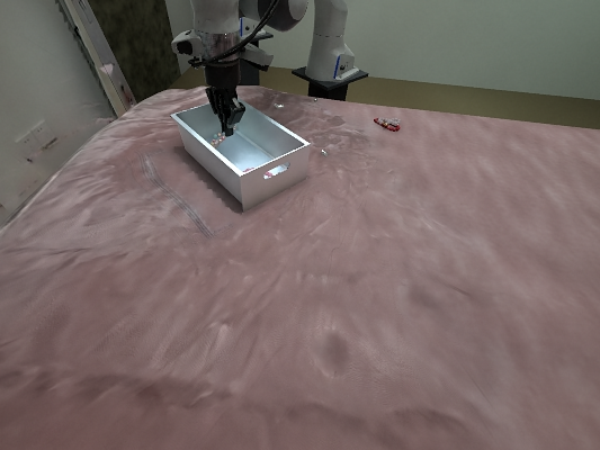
Seen from the camera, which is farther off, the point at [318, 107] or the point at [355, 75]?
Answer: point at [355, 75]
Seen from the camera, which is farther off, the point at [270, 188] or the point at [323, 293]?
Answer: point at [270, 188]
Seen from the camera, which is farther off, the point at [310, 216] or the point at [410, 309]?
Answer: point at [310, 216]
How far does the point at [590, 393] lie from the point of view of this shot? [millimetres] Leave out the unit.
Answer: 407
